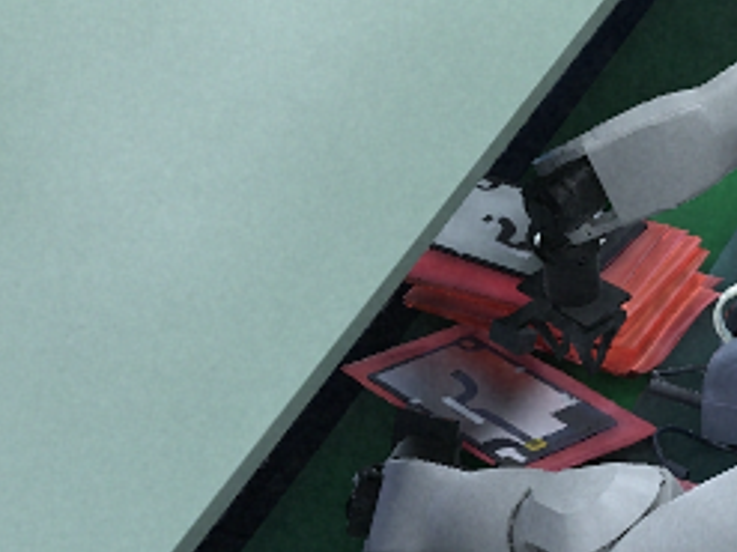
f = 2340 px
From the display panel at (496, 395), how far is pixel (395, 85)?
about 0.50 metres

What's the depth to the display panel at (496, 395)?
about 2.47 metres

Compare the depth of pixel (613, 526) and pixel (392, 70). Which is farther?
pixel (392, 70)

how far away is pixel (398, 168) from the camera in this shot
about 1.98 metres

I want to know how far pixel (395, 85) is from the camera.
about 2.09 metres

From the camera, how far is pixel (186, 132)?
about 2.06 metres

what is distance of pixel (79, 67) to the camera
about 2.18 metres

